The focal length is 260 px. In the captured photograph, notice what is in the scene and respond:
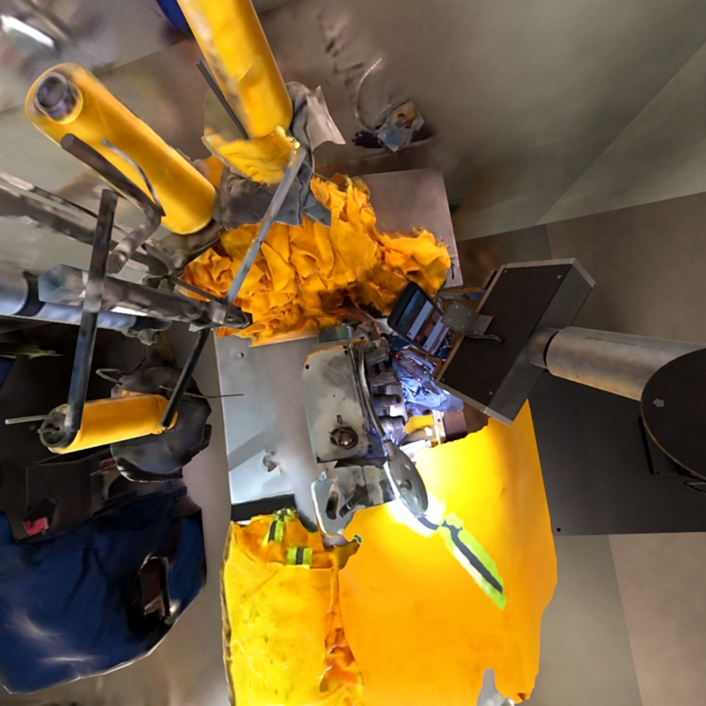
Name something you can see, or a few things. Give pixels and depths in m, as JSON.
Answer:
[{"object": "yellow thread cone", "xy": [260, 79], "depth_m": 0.291}, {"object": "black phone", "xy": [426, 326], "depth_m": 0.457}, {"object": "navy cloth", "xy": [47, 627], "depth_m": 0.882}, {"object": "thread stand", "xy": [135, 254], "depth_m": 0.360}]

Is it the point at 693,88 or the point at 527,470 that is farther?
the point at 693,88

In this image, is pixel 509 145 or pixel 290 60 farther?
pixel 509 145

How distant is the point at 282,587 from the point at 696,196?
2.004 metres

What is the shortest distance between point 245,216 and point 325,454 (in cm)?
34.9

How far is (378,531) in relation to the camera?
453 mm

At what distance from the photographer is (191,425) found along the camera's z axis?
1.157 feet

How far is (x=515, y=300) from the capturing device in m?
0.267

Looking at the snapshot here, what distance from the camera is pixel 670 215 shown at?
1104 mm

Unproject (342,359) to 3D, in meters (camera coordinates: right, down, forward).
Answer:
(-0.015, 0.009, 0.371)

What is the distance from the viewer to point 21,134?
531mm

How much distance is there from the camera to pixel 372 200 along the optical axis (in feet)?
1.939

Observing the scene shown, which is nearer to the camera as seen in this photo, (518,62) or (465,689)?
(465,689)

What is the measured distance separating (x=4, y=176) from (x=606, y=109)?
1.111 m

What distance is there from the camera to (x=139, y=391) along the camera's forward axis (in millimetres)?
349

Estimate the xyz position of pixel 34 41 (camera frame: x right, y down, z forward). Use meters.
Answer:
(-0.587, -0.575, 0.484)

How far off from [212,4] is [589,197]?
1350 mm

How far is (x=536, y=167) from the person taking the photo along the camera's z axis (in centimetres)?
81.8
